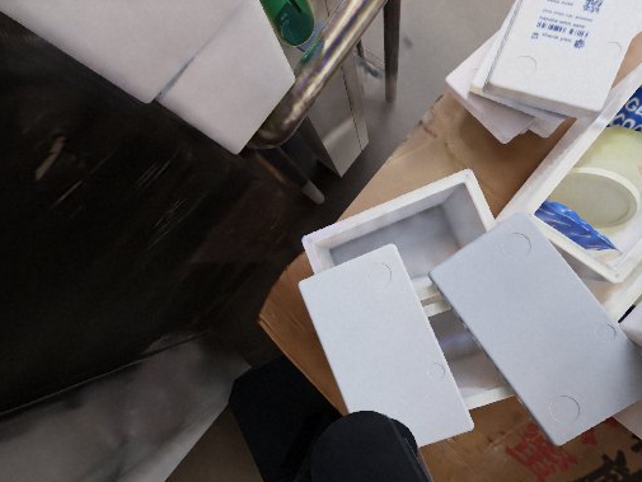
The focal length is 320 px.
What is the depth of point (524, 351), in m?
0.393
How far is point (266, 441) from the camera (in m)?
1.169
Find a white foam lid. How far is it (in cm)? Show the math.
Pixel: (488, 277)
Endpoints: (494, 366), (592, 294)
Size in the image = sqrt((592 - 494)^2 + (366 - 294)^2) = 122 px
Real size ≈ 14.5 cm
Distance from the camera = focal length * real size / size in the image = 320 * 14.5 / 122 = 38.0 cm
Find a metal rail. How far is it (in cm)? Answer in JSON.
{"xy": [354, 13], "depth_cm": 49.9}
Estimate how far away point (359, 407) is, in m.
0.421
